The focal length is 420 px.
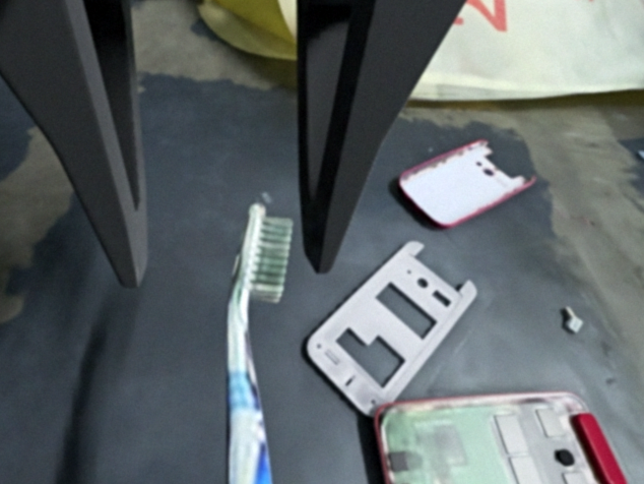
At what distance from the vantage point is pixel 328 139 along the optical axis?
79mm

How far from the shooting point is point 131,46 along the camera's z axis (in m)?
0.090

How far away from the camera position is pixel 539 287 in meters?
0.285

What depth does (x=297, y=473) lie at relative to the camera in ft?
0.660

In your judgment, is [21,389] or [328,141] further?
[21,389]

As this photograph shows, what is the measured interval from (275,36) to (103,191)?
1.300ft

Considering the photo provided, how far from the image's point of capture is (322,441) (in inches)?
8.28

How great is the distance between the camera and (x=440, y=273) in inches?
10.91

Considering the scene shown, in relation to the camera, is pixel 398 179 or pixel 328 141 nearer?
pixel 328 141

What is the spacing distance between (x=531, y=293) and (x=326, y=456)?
162 mm

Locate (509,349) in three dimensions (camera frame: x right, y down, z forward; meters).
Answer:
(0.101, 0.055, 0.257)

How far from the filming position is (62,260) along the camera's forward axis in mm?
231

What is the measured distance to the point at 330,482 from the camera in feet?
0.664

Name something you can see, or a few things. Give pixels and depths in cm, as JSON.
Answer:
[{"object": "red phone housing", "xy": [464, 454], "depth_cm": 21.1}]

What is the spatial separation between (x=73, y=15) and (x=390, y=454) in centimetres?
20.5

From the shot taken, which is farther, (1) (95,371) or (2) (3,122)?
(2) (3,122)

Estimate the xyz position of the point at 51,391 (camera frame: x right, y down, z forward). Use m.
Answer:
(-0.131, 0.068, 0.196)

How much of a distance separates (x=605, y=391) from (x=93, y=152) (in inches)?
11.09
